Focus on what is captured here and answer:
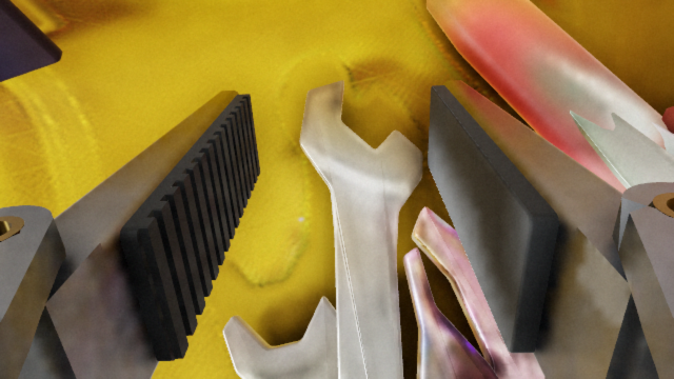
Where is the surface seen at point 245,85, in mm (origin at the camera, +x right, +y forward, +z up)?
(-25, 124, 29)

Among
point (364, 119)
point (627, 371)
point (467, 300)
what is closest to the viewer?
point (627, 371)

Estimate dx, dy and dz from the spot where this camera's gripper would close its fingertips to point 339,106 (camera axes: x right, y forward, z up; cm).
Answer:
(-0.1, 0.3, 0.6)

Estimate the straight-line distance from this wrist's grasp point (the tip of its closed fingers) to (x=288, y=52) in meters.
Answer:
0.030

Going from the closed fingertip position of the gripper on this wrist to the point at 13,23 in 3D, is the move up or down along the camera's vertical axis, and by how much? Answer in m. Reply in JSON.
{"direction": "up", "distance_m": 0.017}

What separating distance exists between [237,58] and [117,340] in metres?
0.090

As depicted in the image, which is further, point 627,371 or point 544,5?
point 544,5

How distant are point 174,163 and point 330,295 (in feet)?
0.192

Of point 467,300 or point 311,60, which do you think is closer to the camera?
point 467,300

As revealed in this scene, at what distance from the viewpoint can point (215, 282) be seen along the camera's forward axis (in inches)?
4.48

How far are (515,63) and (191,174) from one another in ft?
0.264

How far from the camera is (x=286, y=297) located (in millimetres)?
112

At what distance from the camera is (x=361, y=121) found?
0.122 meters

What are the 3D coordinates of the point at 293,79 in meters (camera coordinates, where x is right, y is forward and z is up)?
(-0.012, 0.124, 0.030)

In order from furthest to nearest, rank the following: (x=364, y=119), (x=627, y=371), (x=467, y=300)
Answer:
(x=364, y=119), (x=467, y=300), (x=627, y=371)

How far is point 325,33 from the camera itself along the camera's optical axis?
0.402 feet

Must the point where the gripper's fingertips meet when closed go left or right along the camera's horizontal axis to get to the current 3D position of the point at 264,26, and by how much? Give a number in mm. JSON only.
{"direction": "left", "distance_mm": 20}

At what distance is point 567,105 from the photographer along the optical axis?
0.336 ft

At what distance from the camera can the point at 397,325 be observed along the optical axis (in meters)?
0.100

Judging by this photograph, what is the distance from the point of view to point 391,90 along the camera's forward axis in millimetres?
124

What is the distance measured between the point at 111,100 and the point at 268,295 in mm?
68

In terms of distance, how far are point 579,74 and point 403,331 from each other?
73 millimetres

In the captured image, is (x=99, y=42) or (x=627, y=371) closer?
(x=627, y=371)

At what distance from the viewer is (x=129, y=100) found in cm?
12.3

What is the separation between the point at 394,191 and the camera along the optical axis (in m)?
0.108

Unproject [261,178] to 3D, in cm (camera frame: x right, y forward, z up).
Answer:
(-2.0, 11.9, 0.3)
